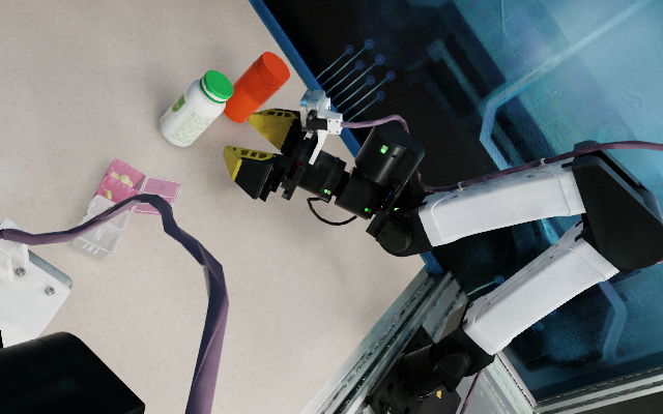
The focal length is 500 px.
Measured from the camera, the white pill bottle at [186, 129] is 64 cm away.
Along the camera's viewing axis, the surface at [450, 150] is 95 cm out.
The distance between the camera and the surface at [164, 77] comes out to 71 cm.
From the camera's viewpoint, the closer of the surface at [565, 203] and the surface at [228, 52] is the surface at [565, 203].
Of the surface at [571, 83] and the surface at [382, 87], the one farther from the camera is the surface at [382, 87].
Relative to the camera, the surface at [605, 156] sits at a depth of 54 cm.
